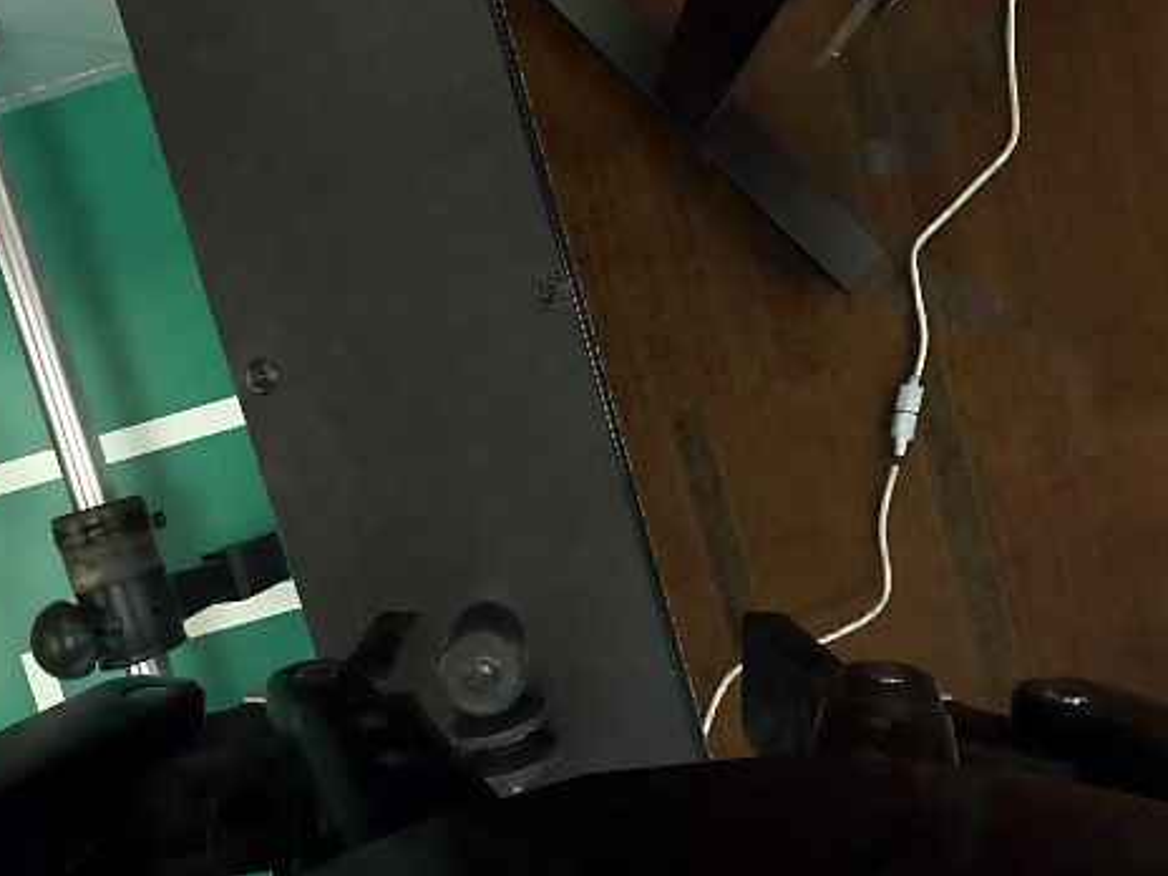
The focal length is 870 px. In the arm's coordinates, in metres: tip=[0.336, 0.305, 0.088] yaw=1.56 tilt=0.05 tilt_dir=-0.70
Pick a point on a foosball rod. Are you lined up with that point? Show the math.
Foosball rod: at (114, 567)
Going straight down, the gripper lands at: (567, 531)
Error right in the picture ≈ -0.163 m
Error up in the picture ≈ -0.019 m
Picture right, in the arm's axes = (cos(yaw), sin(yaw)) = (cos(1.56), sin(1.56)) = (0.011, 1.000)
Picture up, in the arm's axes = (-sin(yaw), cos(yaw)) = (-1.000, 0.011)
Move = error right × picture right + error up × picture up = -0.163 × (0.011, 1.000) + (-0.019) × (-1.000, 0.011) = (0.017, -0.163) m
Target = tip + move = (0.336, 0.305) + (0.017, -0.163) = (0.353, 0.142) m
Distance to move = √(0.017² + (-0.163)²) = 0.164 m
Lined up (within 0.02 m)? 0.164 ≥ 0.02, so no
